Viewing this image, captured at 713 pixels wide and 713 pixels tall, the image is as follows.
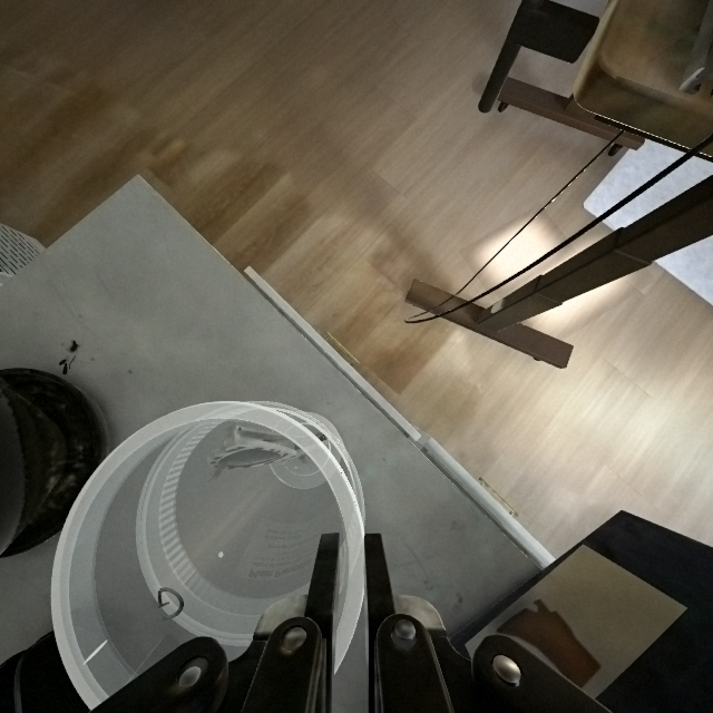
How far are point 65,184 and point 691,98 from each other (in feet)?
5.555

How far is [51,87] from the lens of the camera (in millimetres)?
1016

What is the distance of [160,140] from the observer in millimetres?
989

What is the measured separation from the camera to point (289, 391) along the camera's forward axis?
0.267 metres

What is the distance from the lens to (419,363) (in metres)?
0.887

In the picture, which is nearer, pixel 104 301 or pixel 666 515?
pixel 104 301

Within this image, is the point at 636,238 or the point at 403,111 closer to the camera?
the point at 636,238

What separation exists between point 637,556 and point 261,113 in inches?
61.93

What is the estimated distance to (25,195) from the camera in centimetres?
95.6

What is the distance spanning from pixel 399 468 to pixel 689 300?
1.436 metres

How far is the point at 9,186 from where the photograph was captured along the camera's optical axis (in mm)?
960

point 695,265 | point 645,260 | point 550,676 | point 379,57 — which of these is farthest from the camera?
point 379,57

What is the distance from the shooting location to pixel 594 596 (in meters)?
0.204

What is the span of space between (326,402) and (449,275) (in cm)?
85.0

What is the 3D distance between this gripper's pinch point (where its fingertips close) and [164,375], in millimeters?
280

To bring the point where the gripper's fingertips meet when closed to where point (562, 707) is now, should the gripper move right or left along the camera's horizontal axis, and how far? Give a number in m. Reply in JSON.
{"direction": "right", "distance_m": 0.036}

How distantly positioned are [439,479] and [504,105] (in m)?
1.465

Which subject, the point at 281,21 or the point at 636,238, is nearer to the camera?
the point at 636,238

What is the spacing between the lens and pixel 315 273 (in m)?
0.926

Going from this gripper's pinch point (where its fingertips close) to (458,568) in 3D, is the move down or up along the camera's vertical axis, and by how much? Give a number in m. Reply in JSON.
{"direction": "down", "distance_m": 0.138}

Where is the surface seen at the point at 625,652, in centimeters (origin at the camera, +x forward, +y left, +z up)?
(16.9, -18.8, -20.7)

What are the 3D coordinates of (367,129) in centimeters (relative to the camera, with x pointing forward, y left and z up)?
(100.3, -4.4, 94.2)

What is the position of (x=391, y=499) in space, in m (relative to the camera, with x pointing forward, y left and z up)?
(0.254, -0.037, -0.151)

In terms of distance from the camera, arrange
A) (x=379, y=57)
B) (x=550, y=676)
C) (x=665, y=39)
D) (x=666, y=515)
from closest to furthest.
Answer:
(x=550, y=676) < (x=665, y=39) < (x=666, y=515) < (x=379, y=57)

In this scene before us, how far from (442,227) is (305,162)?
617 millimetres

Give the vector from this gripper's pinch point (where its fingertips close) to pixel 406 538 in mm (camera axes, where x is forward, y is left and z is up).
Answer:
(156, -53, -110)

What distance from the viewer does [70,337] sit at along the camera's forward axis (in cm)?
27.2
